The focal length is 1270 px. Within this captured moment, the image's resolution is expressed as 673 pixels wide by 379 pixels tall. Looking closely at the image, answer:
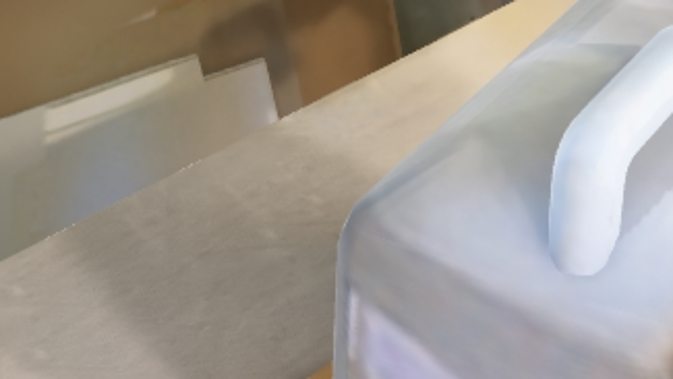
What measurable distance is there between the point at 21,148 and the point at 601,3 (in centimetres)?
85.6

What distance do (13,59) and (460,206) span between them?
876mm

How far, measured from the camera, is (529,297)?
1.259 ft

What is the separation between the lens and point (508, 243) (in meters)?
0.388

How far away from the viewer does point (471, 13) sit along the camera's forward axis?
5.261 feet

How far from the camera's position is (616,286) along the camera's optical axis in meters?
0.375

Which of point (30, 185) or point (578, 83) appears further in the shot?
point (30, 185)

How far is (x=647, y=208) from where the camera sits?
1.248ft

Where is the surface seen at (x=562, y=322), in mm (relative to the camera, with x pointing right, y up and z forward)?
(68, -40, 381)

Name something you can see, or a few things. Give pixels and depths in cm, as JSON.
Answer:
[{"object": "plastic jug", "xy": [500, 319], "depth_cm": 39.2}]

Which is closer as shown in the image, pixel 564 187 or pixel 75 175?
pixel 564 187

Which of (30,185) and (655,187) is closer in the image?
(655,187)

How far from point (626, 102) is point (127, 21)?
0.932 meters

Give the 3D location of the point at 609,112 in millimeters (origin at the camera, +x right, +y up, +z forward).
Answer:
(81, 23, 371)

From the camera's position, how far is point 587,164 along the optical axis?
36.7 cm

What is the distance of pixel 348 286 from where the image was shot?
1.368 ft

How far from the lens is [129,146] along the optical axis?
129.0 centimetres

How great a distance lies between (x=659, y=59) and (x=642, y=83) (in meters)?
0.014
